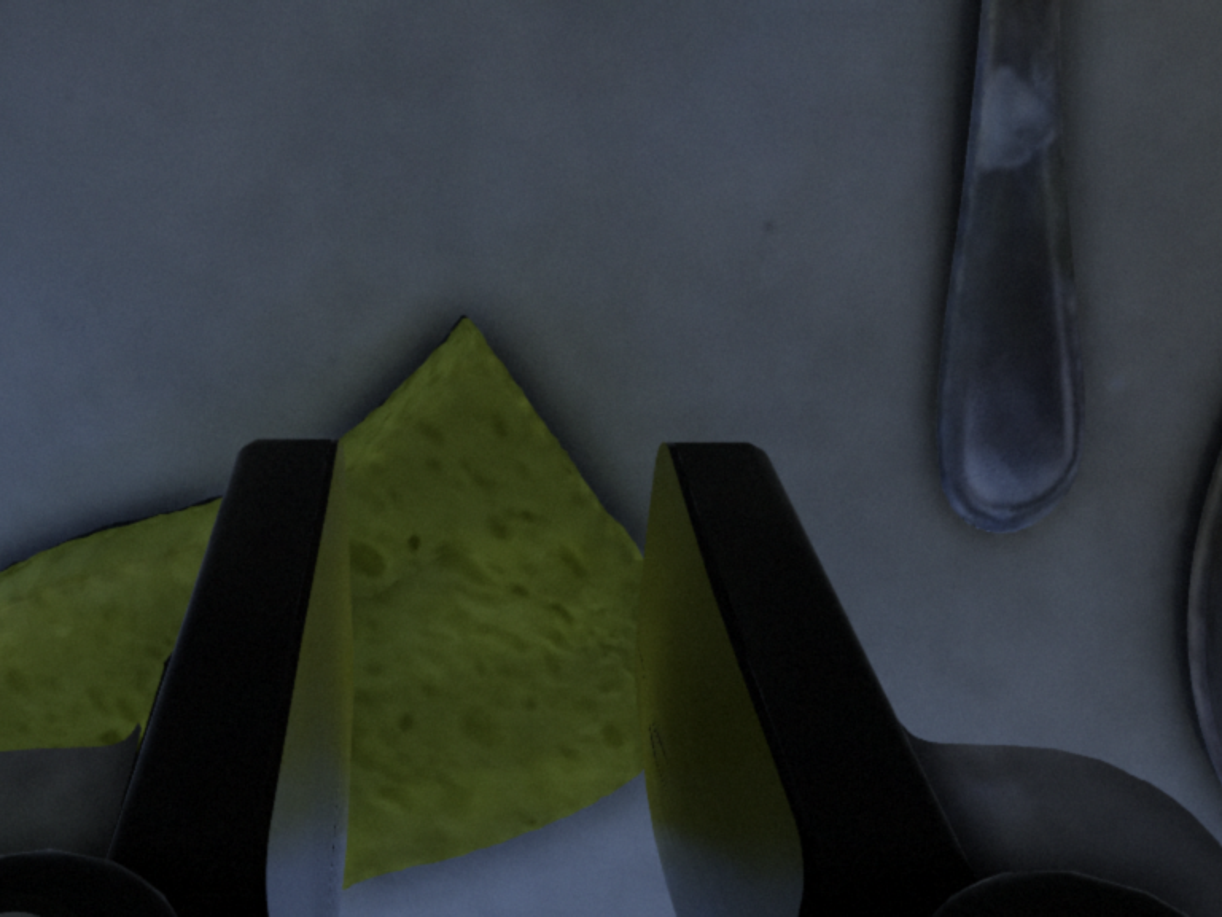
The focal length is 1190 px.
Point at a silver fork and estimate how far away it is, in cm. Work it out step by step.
Pixel: (995, 330)
Opposite edges: (951, 266), (1073, 266)
Size in the image = 1073 − 951 = 122 px
Actual size ≈ 1.9 cm
Depth = focal length × actual size ÷ size in the image = 1190 × 1.9 ÷ 122 = 18.5 cm
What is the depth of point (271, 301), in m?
0.18
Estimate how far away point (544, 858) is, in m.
0.22
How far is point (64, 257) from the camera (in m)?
0.18
